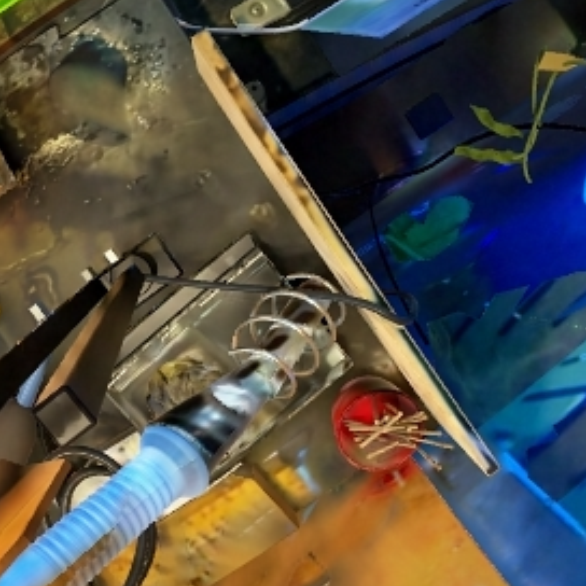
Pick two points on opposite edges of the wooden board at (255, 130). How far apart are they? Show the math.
Real span: about 14.0 cm
Edge pixels: (193, 36), (368, 301)
Apparent span = sqrt((368 - 193)^2 + (301 - 36)^2) = 318 px
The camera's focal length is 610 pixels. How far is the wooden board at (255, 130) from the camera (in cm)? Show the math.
Distance from the camera = focal length * real span / apparent span = 610 * 14.0 / 318 = 26.9 cm
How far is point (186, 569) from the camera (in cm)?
32.5
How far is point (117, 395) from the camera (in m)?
0.316
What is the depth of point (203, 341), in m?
0.333
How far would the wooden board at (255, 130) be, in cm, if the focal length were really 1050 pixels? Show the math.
Distance from the camera = focal length * real span / apparent span = 1050 * 14.0 / 318 = 46.2 cm
